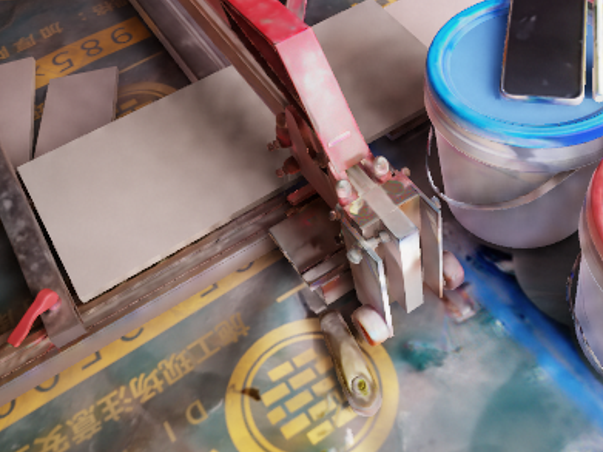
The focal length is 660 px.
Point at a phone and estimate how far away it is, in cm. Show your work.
Position in the image: (545, 22)
Opposite edges: (504, 41), (585, 45)
Size in pixels = √((585 − 504)² + (45 − 41)²) = 81 px
Physical size ≈ 7.7 cm
Distance = focal length × physical size ÷ size in pixels = 660 × 7.7 ÷ 81 = 62.7 cm
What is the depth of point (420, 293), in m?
0.673
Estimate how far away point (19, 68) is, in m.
0.989
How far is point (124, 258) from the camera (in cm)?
71.8
